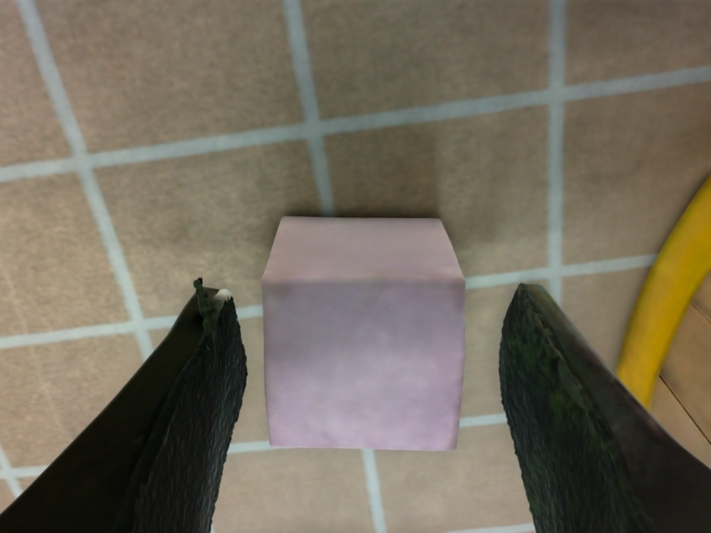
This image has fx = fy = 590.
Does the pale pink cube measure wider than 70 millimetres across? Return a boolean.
false
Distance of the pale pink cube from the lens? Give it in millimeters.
95
